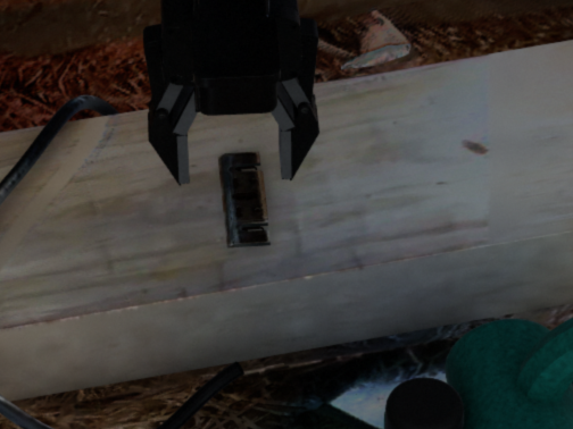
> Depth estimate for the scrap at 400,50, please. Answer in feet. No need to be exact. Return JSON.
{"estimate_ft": 10}
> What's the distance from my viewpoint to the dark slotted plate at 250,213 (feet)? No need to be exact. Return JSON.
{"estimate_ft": 5}
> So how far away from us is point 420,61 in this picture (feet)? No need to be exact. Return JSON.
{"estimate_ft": 10}
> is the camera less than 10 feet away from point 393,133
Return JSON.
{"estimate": true}
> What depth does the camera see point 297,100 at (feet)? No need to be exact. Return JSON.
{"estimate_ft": 5}
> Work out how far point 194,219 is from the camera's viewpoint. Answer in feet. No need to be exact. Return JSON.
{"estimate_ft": 5}
